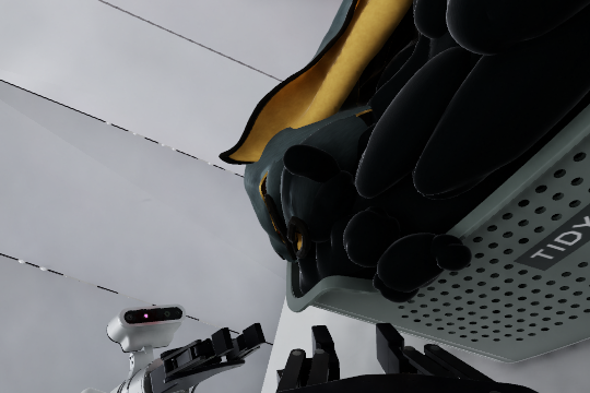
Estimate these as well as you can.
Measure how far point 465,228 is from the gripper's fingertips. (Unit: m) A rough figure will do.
About 0.09 metres.
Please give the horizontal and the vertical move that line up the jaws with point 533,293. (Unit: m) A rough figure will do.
0.13 metres right, 0.01 metres up.
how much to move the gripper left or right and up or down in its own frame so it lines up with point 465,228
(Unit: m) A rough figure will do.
0.06 metres right, 0.05 metres up.
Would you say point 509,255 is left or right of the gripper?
Right.
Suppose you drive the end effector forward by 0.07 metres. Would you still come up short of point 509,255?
No.
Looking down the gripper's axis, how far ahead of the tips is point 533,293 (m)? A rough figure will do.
About 0.05 metres.
